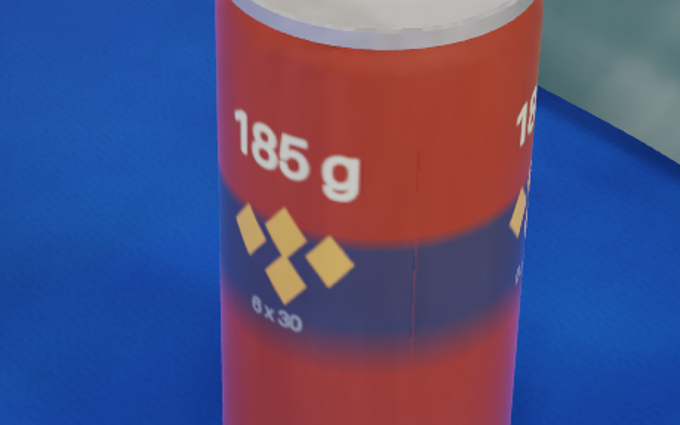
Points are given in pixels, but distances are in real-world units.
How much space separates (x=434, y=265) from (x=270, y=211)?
0.03 metres

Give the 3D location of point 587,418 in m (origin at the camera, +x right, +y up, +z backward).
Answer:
(0.047, -0.039, -0.406)

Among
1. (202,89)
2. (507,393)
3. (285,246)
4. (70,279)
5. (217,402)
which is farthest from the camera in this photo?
(202,89)

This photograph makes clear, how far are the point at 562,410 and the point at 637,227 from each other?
6.5 centimetres

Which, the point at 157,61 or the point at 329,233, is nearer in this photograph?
the point at 329,233

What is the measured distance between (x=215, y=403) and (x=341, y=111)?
0.10m

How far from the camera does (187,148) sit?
0.48 m

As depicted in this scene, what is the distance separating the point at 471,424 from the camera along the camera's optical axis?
0.36 metres

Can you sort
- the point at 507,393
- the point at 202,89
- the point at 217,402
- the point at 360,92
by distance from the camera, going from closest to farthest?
the point at 360,92 < the point at 507,393 < the point at 217,402 < the point at 202,89

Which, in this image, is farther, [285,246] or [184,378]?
[184,378]

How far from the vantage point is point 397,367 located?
0.35 metres

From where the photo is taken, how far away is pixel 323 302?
34.3 centimetres

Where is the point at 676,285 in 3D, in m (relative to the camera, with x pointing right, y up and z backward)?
(0.070, -0.015, -0.441)

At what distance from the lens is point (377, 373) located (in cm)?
35.0

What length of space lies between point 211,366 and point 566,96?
106 millimetres

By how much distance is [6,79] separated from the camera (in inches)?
19.86

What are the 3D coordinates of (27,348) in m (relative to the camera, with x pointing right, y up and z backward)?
(-0.062, -0.027, -0.421)

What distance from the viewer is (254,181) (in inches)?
13.34

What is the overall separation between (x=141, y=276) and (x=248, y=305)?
9.0 cm

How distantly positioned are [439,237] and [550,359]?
0.09 metres

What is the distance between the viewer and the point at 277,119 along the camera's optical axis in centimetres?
32.8

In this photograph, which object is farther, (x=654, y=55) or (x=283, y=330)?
(x=654, y=55)

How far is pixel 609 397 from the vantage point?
16.17 inches
